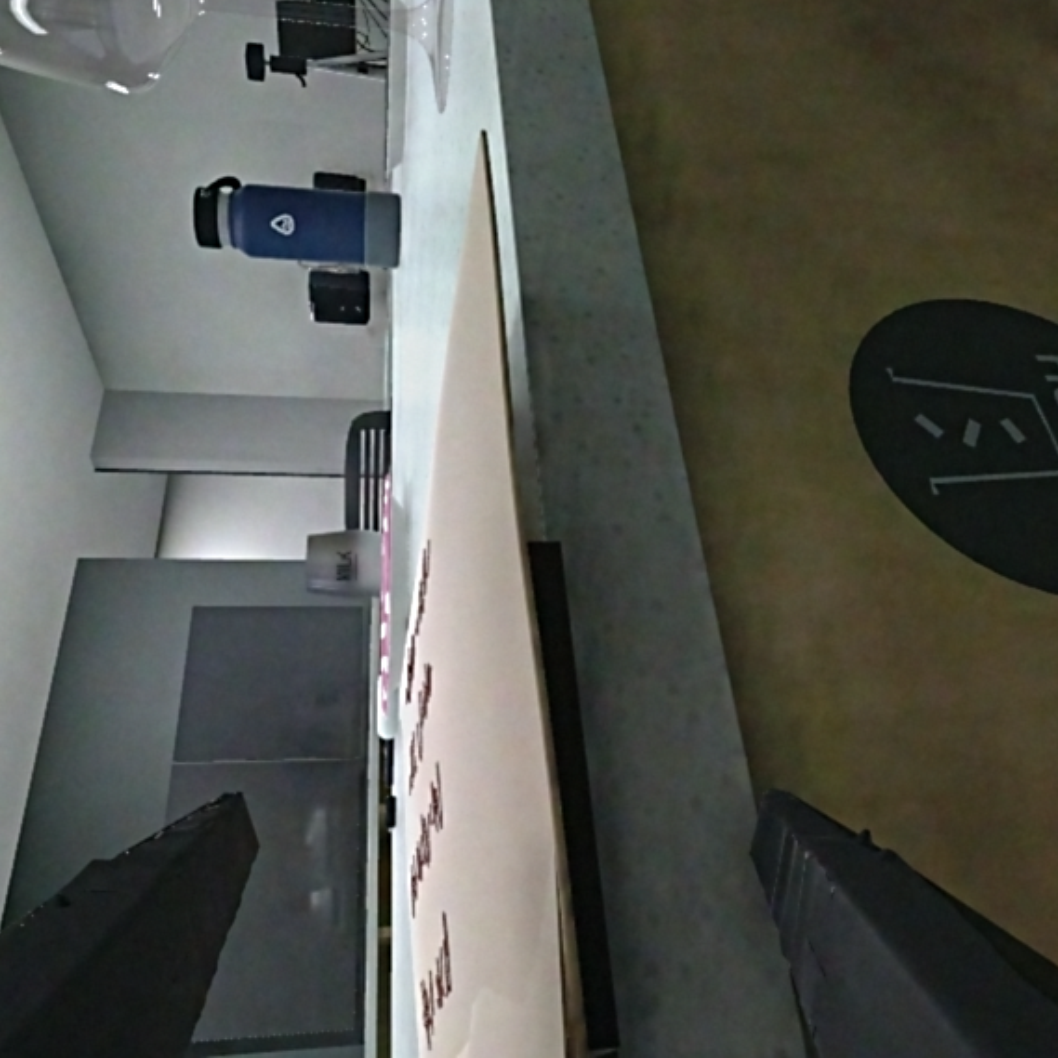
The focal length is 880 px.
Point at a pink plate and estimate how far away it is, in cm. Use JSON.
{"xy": [393, 545], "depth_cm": 73.9}
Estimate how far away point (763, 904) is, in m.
0.14
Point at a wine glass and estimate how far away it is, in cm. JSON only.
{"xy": [28, 19], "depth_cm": 37.3}
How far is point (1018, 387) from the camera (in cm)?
25.1
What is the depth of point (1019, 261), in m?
0.28
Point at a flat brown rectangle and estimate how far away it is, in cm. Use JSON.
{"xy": [523, 796], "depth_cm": 12.5}
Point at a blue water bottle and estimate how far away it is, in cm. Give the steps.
Position in the image: (305, 238)
Opposite edges: (307, 261), (311, 188)
Span in pixels = sqrt((311 - 307)^2 + (261 - 188)^2) = 73 px
Physical span: about 8.6 cm
Distance from the camera = focal length * physical span / span in pixels = 880 * 8.6 / 73 = 103.7 cm
